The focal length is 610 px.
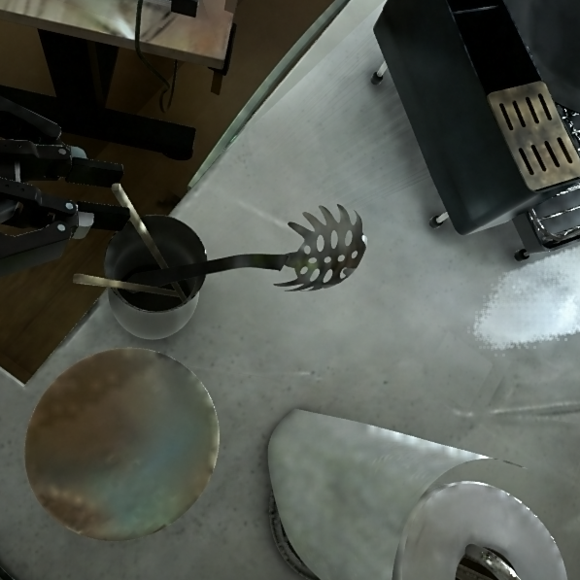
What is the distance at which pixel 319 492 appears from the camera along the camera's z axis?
489 millimetres

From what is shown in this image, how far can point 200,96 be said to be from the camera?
168.6 centimetres

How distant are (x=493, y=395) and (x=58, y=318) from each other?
111.4 cm

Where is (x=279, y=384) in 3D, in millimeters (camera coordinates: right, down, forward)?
(-11, 99, 641)

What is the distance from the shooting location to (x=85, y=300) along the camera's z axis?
1.50 m

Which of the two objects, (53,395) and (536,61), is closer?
(53,395)

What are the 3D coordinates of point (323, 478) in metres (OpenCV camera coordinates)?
(0.026, 0.150, 0.492)

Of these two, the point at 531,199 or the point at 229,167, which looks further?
the point at 229,167

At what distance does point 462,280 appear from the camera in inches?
28.23

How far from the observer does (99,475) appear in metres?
0.38

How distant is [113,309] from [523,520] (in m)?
0.37

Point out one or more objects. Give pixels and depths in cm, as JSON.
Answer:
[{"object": "wooden utensil", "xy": [118, 191], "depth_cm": 43.1}, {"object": "slotted utensil", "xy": [241, 262], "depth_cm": 43.4}, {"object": "cutlery caddy", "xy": [439, 26], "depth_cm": 57.7}]

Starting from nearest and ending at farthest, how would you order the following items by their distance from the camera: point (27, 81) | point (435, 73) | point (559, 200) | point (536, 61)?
1. point (435, 73)
2. point (536, 61)
3. point (559, 200)
4. point (27, 81)

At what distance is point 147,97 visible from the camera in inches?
64.92

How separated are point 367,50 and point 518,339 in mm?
398

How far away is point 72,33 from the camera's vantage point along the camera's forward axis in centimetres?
87.0

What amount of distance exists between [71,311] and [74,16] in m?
0.80

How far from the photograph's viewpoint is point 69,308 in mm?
1486
